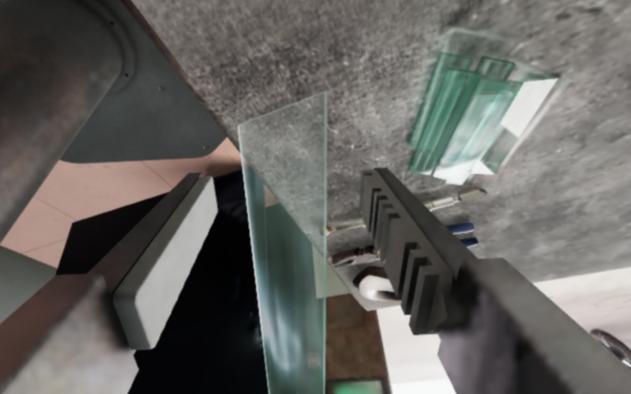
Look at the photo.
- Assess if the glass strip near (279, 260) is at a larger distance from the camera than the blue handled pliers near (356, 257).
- No
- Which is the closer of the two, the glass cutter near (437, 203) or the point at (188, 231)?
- Pretty sure it's the point at (188, 231).
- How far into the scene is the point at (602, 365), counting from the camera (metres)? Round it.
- Somewhere near 0.03 metres.
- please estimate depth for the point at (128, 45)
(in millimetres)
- About 496 millimetres.
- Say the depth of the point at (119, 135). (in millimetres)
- Roughly 653 millimetres from the viewpoint.
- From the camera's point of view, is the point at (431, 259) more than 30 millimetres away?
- Yes
